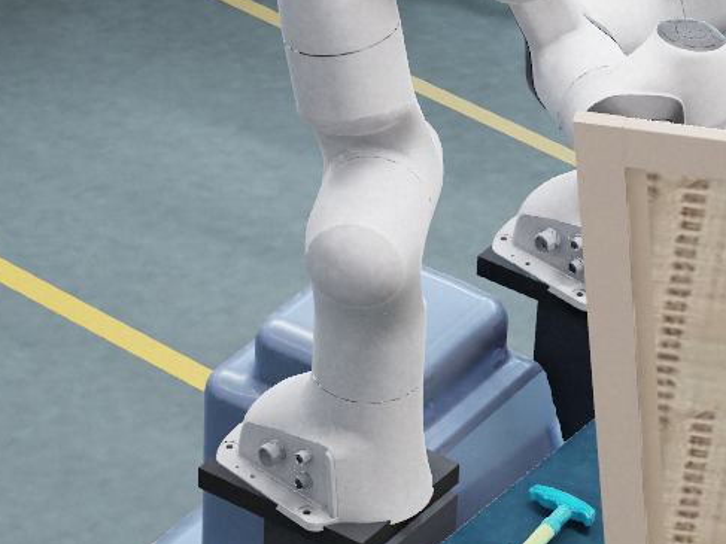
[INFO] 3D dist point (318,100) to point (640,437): 0.8 metres
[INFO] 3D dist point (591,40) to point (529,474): 0.5 metres
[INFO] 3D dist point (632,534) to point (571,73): 1.0 metres
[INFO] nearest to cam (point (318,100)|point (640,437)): point (640,437)
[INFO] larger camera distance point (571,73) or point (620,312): point (571,73)
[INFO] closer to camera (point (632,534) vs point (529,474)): point (632,534)
